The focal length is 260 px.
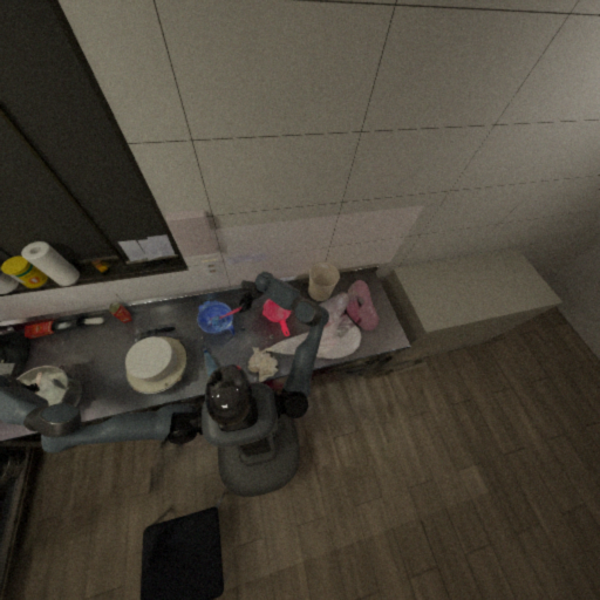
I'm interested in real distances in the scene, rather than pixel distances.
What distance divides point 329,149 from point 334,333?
38.16 inches

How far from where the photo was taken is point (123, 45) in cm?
63.3

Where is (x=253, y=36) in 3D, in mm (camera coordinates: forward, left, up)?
(676, 122, 691)

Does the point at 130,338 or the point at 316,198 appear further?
the point at 130,338

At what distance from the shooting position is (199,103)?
77.2 centimetres

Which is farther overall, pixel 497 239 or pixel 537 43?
pixel 497 239

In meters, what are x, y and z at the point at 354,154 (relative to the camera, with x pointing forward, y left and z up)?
(1.038, -0.220, 0.588)

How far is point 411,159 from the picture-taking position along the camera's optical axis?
1129 millimetres

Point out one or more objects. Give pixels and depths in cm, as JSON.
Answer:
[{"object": "white frosted cake", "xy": [159, 355], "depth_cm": 122.3}, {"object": "paper towel roll", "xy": [41, 249], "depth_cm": 112.0}, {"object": "cream plastic container", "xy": [321, 278], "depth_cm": 173.2}, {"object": "dark stool", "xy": [178, 560], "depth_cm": 132.5}]

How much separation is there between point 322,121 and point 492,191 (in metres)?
1.139

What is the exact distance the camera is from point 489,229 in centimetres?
177.4

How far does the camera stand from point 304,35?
2.290 ft

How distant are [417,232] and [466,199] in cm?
29.6

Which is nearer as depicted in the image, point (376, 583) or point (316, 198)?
point (316, 198)

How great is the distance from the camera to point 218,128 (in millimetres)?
840

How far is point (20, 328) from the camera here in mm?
1438

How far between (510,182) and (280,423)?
2046 millimetres

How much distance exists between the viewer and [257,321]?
1.589m
